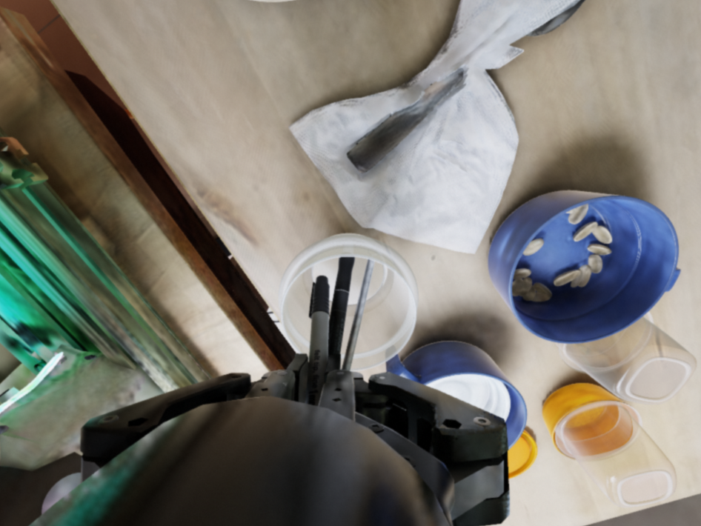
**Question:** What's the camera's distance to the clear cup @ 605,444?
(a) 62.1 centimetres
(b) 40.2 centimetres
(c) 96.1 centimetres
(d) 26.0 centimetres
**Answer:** (d) 26.0 centimetres

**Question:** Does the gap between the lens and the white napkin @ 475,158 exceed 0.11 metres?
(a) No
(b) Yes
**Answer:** (b) Yes

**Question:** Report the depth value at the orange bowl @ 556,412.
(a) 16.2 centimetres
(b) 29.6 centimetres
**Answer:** (b) 29.6 centimetres

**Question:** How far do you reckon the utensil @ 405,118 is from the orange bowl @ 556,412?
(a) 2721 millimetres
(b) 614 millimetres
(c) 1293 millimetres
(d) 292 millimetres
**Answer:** (d) 292 millimetres

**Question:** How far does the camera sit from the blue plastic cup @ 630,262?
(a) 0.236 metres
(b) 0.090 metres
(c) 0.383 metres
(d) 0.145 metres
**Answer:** (a) 0.236 metres

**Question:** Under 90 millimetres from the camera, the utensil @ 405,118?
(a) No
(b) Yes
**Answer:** (a) No

